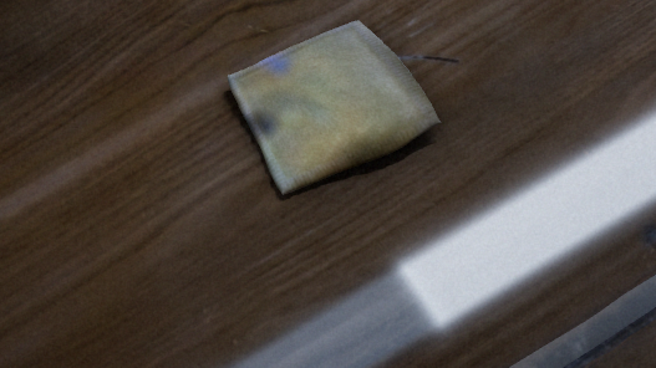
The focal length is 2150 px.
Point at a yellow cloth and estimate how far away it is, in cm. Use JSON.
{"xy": [369, 111], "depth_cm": 127.8}
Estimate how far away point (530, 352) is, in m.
1.225
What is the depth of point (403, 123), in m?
1.275
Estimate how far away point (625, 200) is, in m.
1.265
